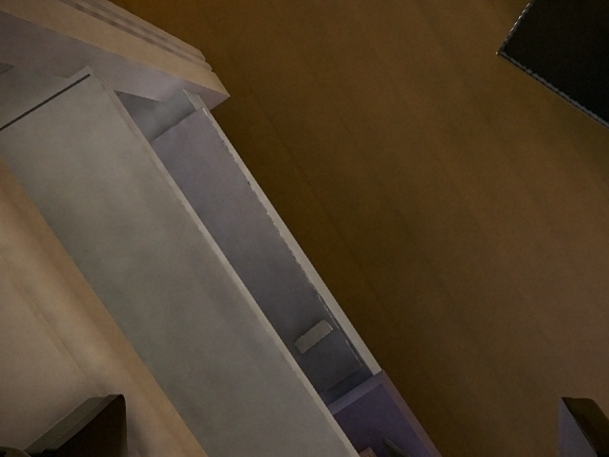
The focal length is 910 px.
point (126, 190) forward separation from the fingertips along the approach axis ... 29.3 cm
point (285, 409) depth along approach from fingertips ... 29.2 cm
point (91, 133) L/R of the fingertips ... left
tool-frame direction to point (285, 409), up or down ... down
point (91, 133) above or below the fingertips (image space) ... above
